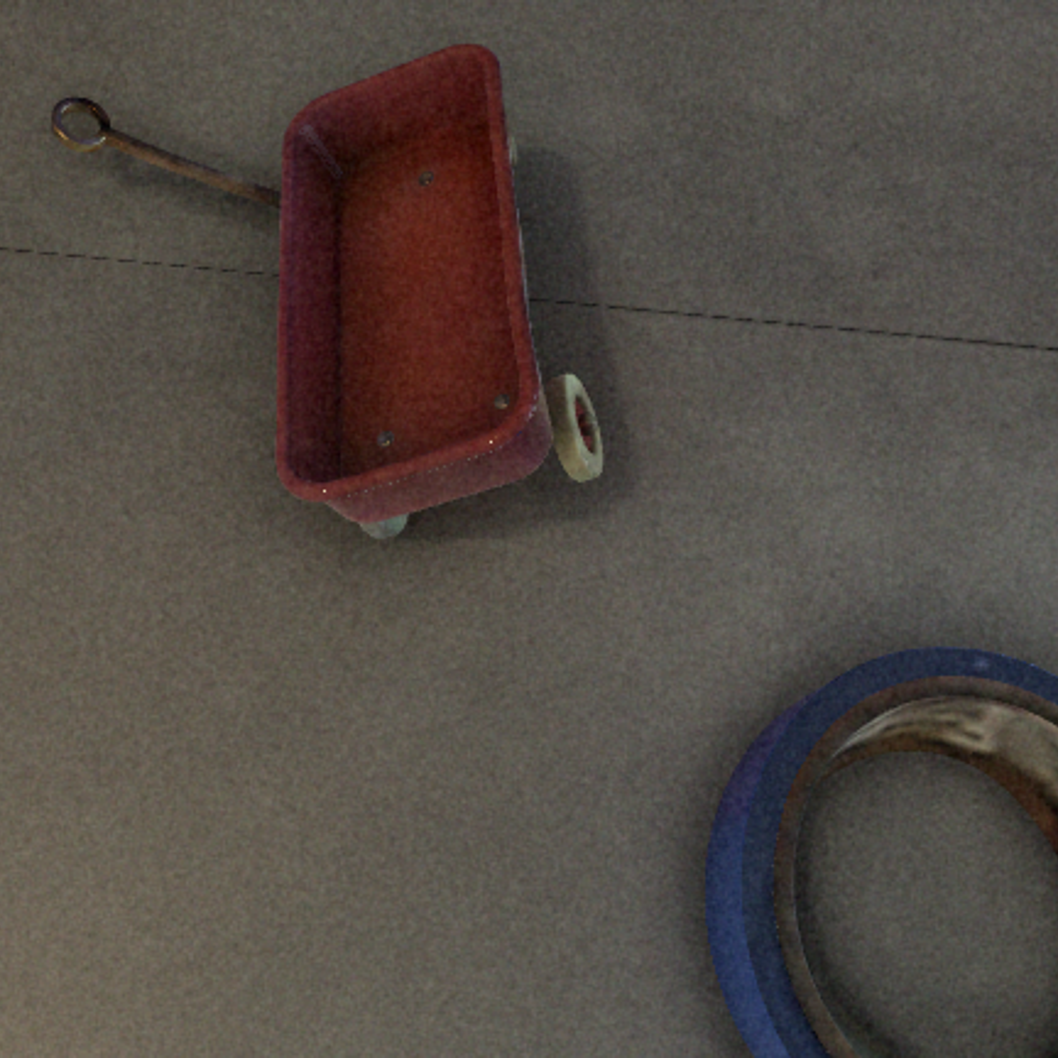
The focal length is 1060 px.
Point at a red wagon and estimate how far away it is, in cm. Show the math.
Position in the image: (437, 361)
Endpoints: (285, 132), (395, 533)
Span in the image = √((395 - 285)² + (533 - 132)²) = 416 px
Physical span ≈ 8.8 cm
Depth = focal length · physical span / span in the image = 1060 · 8.8 / 416 = 22.4 cm
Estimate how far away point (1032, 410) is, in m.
0.268
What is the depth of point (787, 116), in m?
0.288
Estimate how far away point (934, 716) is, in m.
0.218
